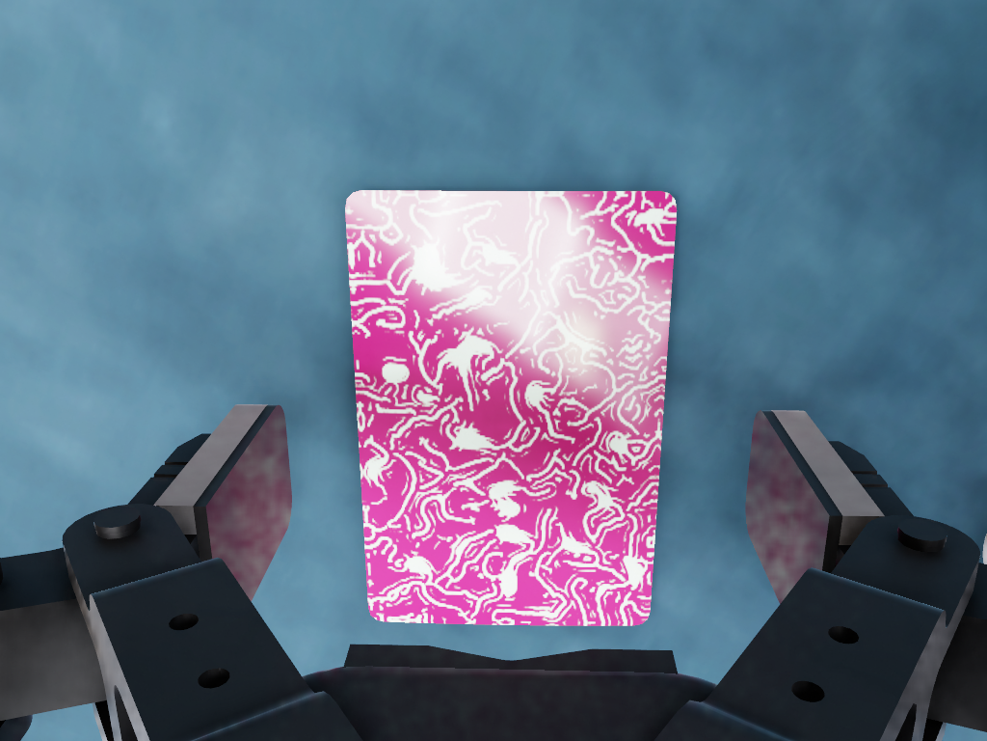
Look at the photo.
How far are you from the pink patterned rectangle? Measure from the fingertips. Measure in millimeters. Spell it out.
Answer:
twenty millimetres
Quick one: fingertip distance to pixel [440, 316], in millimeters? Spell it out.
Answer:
twenty-nine millimetres
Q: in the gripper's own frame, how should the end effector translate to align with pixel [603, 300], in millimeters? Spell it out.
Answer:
fifteen millimetres to the right; twenty-two millimetres up
